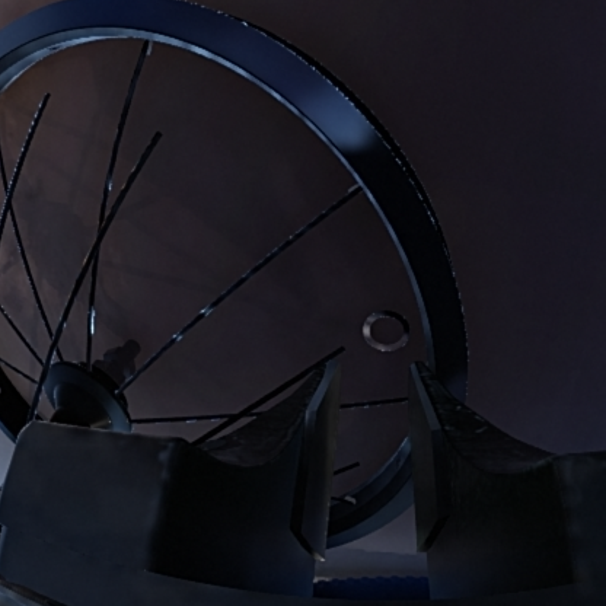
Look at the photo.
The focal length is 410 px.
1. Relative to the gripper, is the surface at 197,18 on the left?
Yes
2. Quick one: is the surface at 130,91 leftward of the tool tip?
Yes
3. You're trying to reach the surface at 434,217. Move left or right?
Right
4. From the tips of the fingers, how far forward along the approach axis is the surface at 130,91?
34 mm
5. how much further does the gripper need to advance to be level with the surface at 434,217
29 mm
